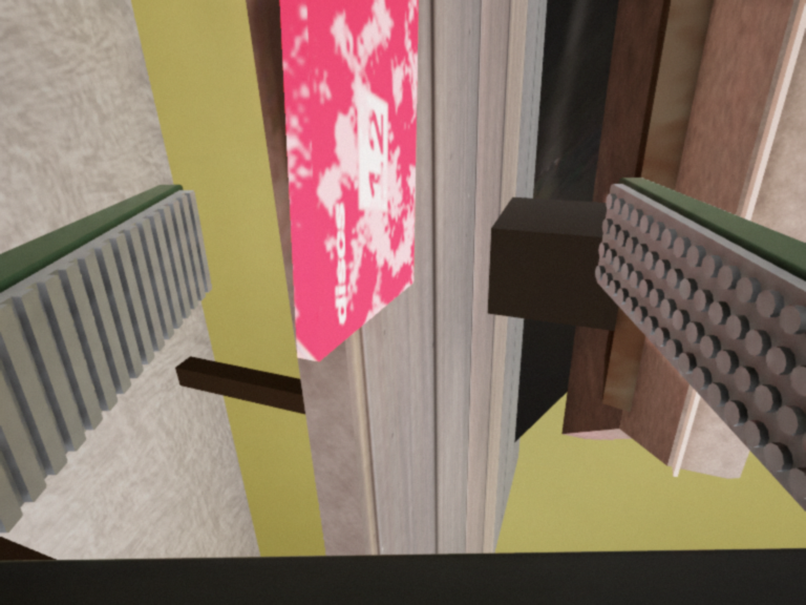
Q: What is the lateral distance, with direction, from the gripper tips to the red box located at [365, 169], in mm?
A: Left 11 millimeters
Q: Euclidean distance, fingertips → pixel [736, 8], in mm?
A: 276 millimeters
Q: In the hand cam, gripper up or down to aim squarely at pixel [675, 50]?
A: Up
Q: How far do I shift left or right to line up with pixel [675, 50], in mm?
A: Right 181 millimeters
